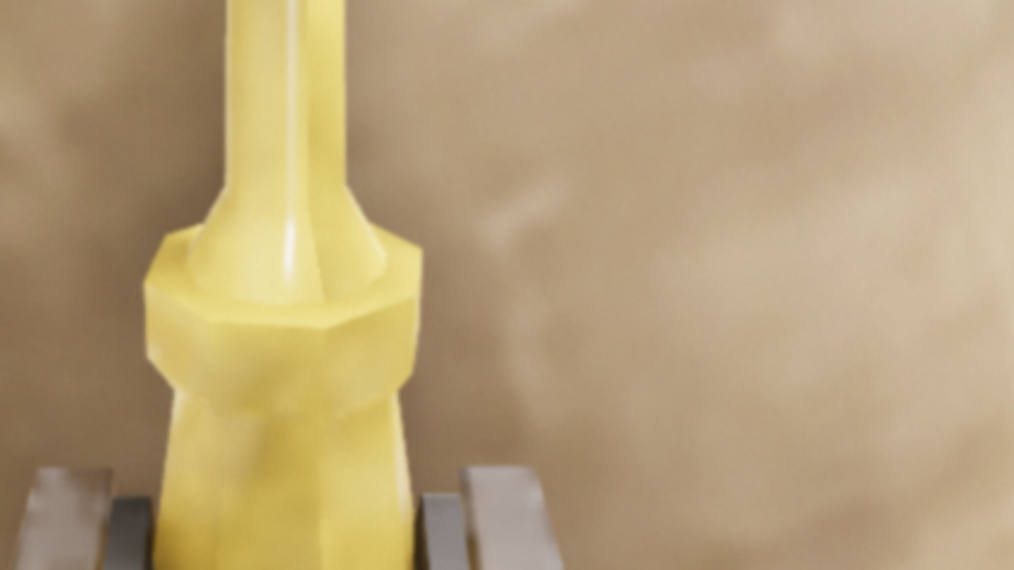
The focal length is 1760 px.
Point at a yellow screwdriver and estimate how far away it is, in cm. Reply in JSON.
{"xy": [294, 354], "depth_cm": 7.8}
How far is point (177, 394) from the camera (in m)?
0.084
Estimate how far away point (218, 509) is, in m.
0.083
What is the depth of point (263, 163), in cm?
7.8
